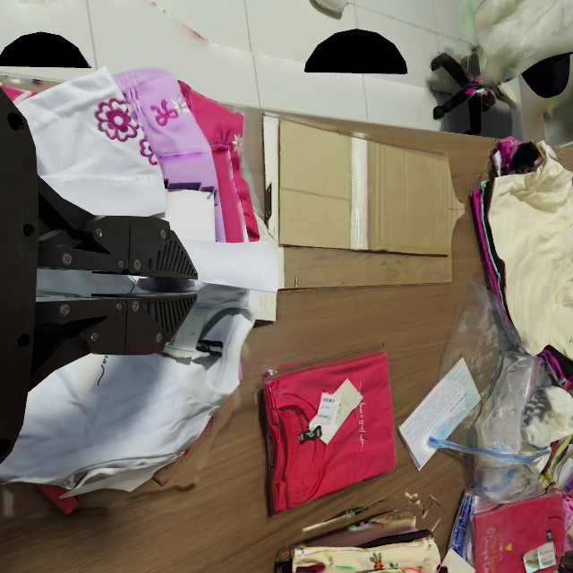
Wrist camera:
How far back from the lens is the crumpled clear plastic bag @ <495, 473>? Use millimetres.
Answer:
Approx. 607 millimetres
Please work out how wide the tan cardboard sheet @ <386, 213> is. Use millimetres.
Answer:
Approx. 187 millimetres
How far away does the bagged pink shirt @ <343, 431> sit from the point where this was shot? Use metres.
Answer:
Approx. 0.474 metres
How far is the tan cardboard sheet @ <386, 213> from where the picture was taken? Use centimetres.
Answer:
Approx. 54.3 centimetres
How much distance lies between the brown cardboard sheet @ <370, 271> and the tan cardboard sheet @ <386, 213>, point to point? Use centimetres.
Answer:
Approx. 11.0 centimetres
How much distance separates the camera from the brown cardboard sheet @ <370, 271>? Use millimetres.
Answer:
Approx. 529 millimetres
